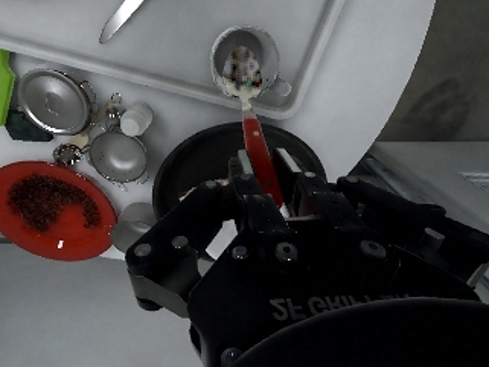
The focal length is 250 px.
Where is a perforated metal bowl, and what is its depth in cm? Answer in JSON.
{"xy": [128, 151], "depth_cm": 44.6}
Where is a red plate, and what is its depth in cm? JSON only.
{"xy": [70, 229], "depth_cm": 54.5}
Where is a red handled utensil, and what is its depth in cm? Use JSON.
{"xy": [247, 87], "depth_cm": 25.1}
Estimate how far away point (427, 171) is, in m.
0.97
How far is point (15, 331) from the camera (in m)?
0.56
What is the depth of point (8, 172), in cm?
45.2
